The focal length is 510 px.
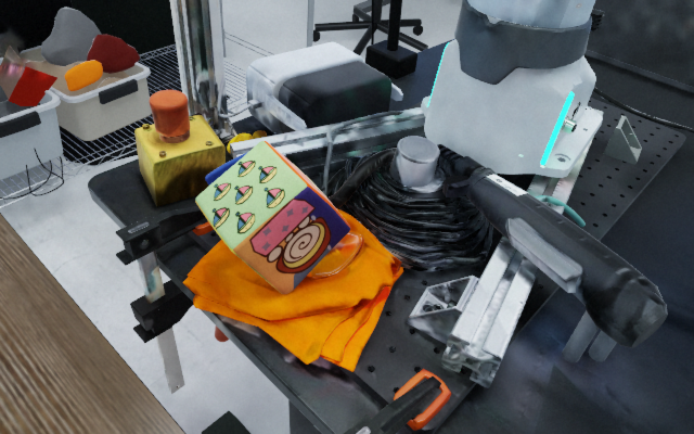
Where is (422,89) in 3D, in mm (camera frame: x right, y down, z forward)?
(116, -197, 780)

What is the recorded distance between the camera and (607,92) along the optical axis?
0.818m

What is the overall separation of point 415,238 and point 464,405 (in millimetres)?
154

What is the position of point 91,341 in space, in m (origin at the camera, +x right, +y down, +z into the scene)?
(-0.205, 0.100, 0.406)

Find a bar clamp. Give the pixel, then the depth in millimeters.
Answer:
(162, 297), 499 millimeters

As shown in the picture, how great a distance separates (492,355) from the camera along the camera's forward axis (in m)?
0.355

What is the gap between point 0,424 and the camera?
0.351 metres

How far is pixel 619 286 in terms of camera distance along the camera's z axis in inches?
14.26

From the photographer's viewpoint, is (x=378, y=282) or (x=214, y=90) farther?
(x=214, y=90)

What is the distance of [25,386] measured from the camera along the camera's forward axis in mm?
373

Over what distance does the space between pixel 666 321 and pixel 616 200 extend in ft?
0.542

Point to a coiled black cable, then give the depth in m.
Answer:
(370, 168), 0.484 m

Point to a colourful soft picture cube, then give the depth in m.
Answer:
(253,203), 0.377 m

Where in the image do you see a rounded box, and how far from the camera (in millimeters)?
(301,94), 579 millimeters

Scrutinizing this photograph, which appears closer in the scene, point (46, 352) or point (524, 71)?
point (46, 352)

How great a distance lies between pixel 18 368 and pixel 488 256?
40.7 centimetres

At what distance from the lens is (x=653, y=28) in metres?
0.817

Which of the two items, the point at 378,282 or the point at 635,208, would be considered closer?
the point at 378,282

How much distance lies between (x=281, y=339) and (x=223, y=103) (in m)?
0.341

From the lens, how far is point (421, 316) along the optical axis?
1.329 feet

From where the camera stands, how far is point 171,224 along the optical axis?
0.462 m
